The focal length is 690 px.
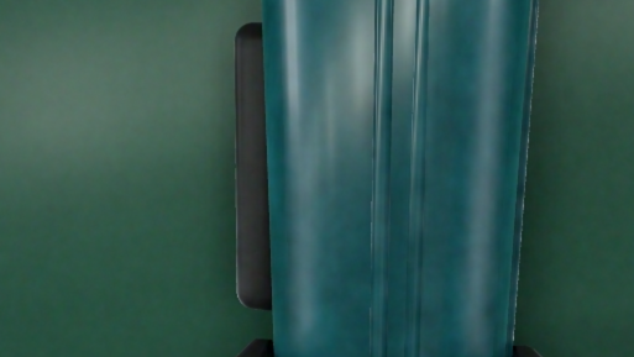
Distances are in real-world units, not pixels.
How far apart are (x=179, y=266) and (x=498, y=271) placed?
0.207 feet

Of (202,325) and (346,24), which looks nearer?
(346,24)

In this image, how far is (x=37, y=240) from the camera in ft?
0.43

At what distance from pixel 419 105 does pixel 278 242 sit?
2.8 centimetres

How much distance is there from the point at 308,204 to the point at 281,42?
0.02 meters

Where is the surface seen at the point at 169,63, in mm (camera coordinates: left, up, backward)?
(26, 20, -126)

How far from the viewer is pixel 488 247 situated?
0.292ft

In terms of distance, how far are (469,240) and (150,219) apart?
0.07 metres

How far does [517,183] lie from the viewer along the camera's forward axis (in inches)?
3.79

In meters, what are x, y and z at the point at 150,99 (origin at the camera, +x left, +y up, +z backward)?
(0.030, 0.014, -0.127)

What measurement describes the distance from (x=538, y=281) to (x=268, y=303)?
0.05 m

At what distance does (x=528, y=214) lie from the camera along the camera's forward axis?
0.12 meters

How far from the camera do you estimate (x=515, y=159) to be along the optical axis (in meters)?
0.09

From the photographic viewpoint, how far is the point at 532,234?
122 mm

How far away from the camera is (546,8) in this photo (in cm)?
11.7

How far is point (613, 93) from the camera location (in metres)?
0.12

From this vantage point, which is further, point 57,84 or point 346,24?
point 57,84

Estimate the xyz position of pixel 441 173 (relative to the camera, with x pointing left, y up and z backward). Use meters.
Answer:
(-0.015, 0.001, -0.085)

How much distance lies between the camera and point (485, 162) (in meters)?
0.09

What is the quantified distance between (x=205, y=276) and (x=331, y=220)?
4.8 cm

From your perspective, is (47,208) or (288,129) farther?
(47,208)
